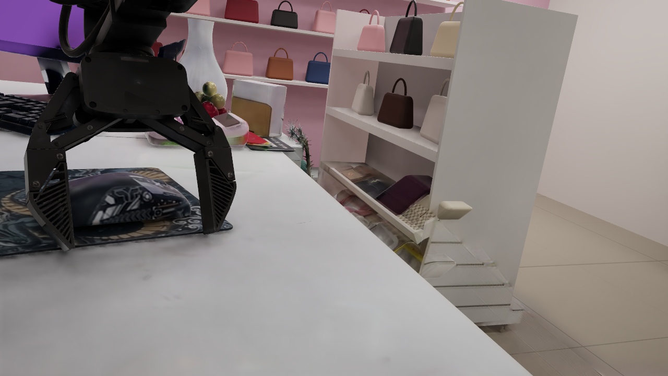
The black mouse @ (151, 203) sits 43.5 cm from the camera.
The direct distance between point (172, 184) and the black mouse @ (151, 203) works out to 13.0 cm.
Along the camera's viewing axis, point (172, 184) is 56.1 cm out.
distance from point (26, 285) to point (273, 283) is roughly 16.0 cm
